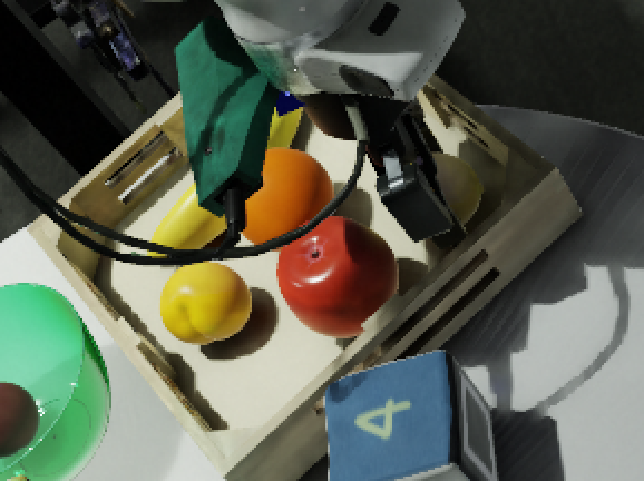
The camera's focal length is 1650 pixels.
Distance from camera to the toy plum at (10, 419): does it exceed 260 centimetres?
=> No
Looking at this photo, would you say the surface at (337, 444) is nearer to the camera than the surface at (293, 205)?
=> Yes
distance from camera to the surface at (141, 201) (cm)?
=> 124.5 centimetres
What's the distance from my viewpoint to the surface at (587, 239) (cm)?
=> 105.1 centimetres
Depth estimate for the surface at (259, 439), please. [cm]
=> 100.9 centimetres
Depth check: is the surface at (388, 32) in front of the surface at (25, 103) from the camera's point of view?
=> Yes
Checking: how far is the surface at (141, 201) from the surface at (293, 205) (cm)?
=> 18.7 centimetres
